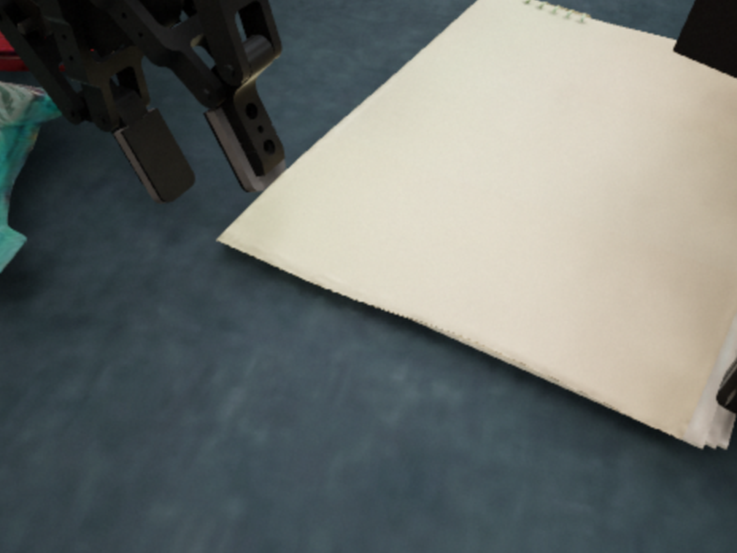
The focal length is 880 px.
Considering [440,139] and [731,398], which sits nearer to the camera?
[731,398]

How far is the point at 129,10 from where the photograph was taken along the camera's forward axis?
1.046 feet

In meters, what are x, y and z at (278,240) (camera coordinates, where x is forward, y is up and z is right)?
(0.405, 0.016, -0.041)

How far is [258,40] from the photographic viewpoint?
323mm

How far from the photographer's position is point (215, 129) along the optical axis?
13.47 inches

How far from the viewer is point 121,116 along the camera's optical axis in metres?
0.376

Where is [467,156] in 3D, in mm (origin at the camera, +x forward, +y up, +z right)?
(455, 62, 52)

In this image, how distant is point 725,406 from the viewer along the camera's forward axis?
335 mm

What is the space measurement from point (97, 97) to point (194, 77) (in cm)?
6.2

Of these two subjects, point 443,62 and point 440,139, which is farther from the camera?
point 443,62

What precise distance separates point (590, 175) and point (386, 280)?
12.5cm

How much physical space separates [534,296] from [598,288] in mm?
29

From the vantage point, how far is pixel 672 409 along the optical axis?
0.335 metres

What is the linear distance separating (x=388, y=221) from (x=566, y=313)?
97 millimetres

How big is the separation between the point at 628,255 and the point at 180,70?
21.0 centimetres

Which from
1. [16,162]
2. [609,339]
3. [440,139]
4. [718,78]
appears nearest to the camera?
[609,339]

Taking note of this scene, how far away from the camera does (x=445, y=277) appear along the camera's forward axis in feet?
1.274

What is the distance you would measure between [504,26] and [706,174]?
176mm

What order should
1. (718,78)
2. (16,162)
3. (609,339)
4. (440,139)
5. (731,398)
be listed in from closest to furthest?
(731,398) < (609,339) < (16,162) < (440,139) < (718,78)

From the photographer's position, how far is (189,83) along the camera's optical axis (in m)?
0.333

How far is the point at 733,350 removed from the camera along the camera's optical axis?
1.195 feet

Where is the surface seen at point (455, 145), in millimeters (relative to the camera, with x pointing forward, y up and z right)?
(463, 69, 46)

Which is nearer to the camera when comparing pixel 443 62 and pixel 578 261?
pixel 578 261
